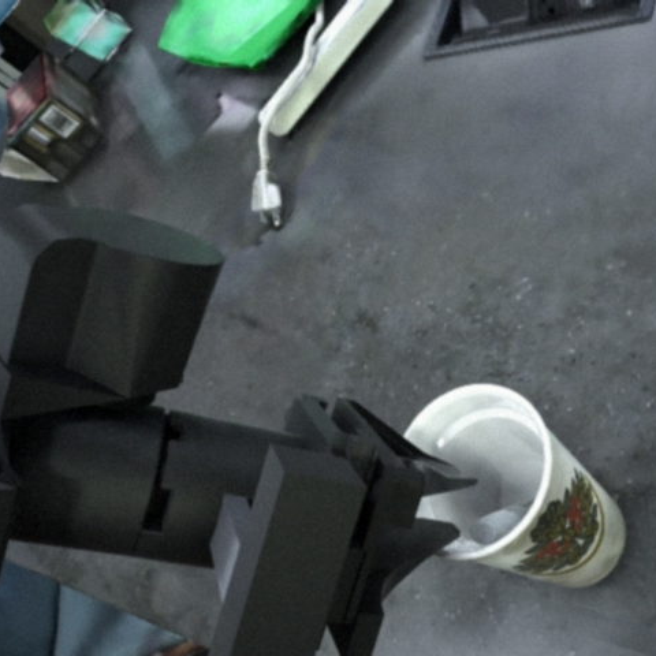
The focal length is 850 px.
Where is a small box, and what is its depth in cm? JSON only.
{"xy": [77, 129], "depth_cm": 107.9}
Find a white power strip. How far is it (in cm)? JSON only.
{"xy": [335, 43], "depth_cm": 85.2}
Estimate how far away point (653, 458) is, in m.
0.533
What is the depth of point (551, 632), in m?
0.521
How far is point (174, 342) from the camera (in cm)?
28.8
